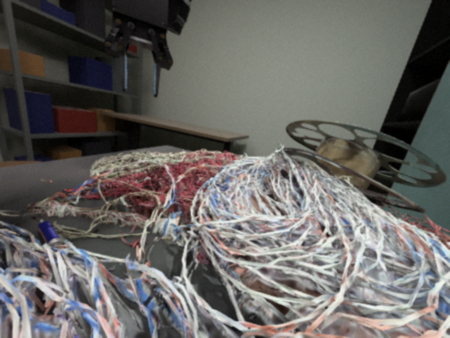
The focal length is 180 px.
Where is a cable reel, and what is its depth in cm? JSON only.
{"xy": [358, 157], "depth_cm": 32.4}
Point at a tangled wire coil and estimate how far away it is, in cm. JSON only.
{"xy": [69, 290], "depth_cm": 11.3}
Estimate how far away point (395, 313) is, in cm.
11.1
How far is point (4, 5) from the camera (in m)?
1.062
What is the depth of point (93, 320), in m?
0.091
